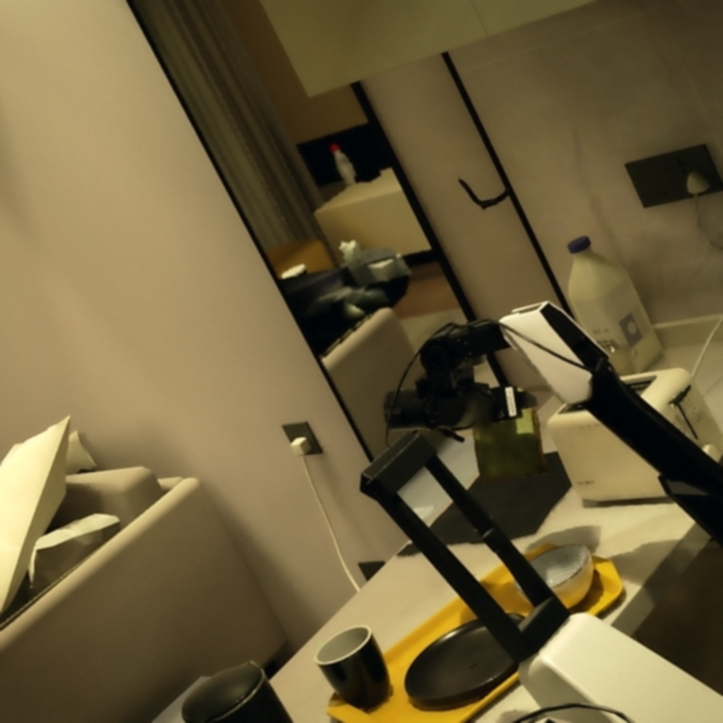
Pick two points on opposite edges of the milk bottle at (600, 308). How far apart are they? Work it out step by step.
Actual size ≈ 11.2 cm
Endpoints: (579, 319), (636, 292)
Size in pixels = sqrt((636 - 579)^2 + (319 - 292)^2) = 63 px
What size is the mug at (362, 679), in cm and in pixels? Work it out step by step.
Actual size ≈ 12.0 cm
Endpoints: (336, 634), (378, 705)
Size in pixels = sqrt((378 - 336)^2 + (705 - 634)^2) = 82 px
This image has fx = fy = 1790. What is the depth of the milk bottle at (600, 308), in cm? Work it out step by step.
Distance = focal length * actual size / size in pixels = 1790 * 11.2 / 63 = 318.2 cm
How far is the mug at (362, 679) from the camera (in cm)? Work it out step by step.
Distance = focal length * actual size / size in pixels = 1790 * 12.0 / 82 = 262.0 cm
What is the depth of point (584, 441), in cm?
273.8
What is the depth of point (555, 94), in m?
3.15
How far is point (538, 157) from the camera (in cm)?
324.8
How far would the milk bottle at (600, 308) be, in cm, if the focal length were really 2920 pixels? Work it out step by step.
Distance = focal length * actual size / size in pixels = 2920 * 11.2 / 63 = 519.1 cm
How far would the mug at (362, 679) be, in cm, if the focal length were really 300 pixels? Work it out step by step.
Distance = focal length * actual size / size in pixels = 300 * 12.0 / 82 = 43.9 cm
